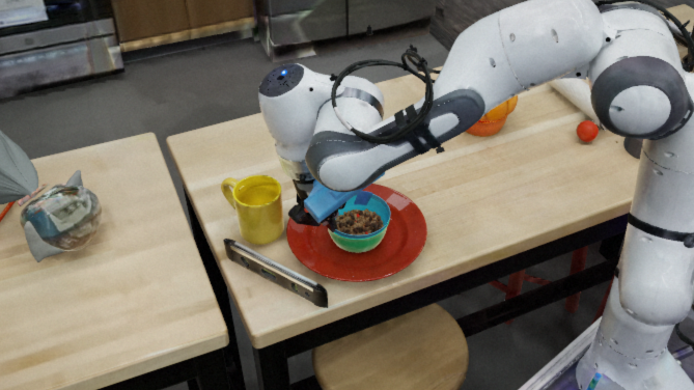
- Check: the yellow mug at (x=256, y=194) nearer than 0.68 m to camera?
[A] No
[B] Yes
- A
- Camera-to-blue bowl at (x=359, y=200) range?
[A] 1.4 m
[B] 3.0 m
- A
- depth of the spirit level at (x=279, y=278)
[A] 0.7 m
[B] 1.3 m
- B
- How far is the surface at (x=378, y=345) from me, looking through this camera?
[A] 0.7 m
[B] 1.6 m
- B
